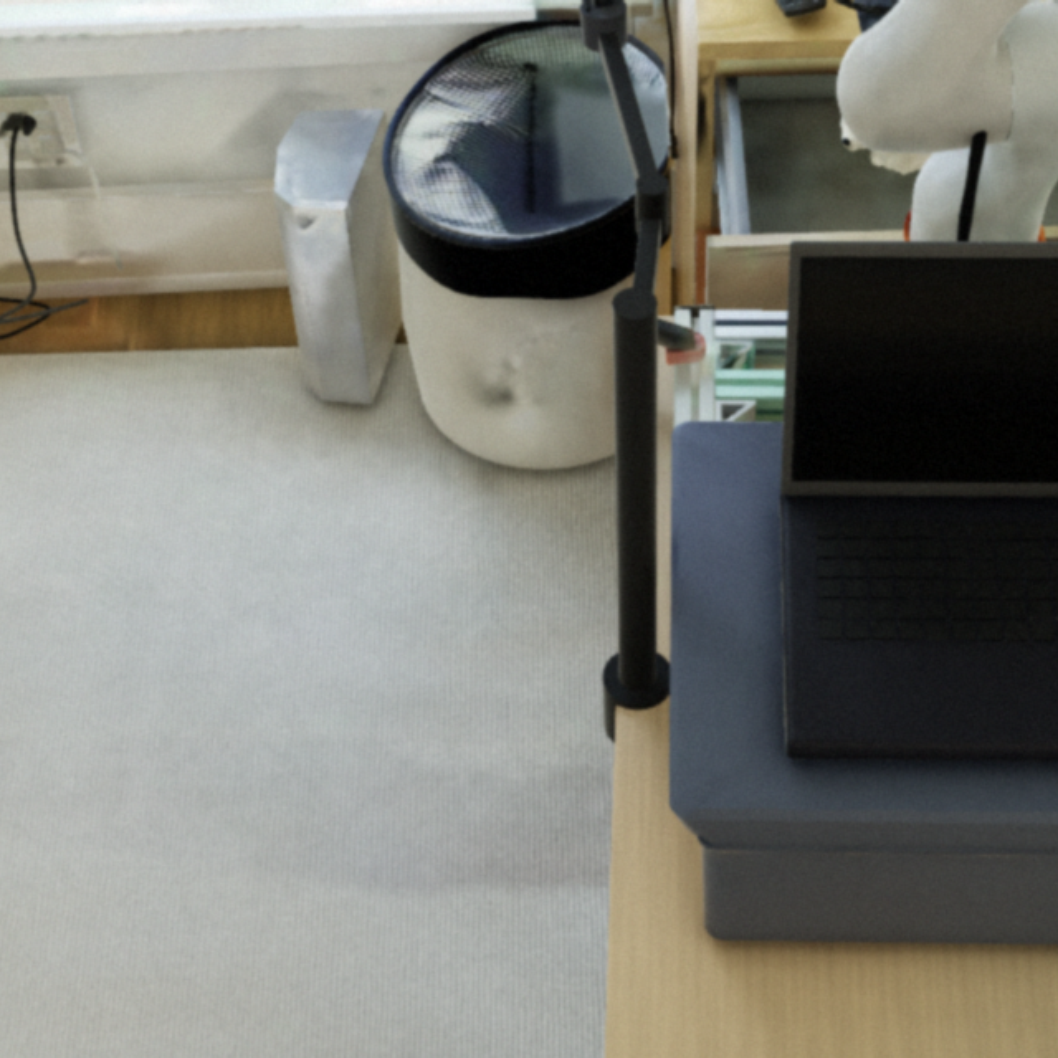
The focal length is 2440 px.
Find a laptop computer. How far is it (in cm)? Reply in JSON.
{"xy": [971, 612], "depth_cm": 185.1}
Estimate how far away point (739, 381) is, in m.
2.245
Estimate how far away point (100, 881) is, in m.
2.789
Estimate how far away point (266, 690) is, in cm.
296.1
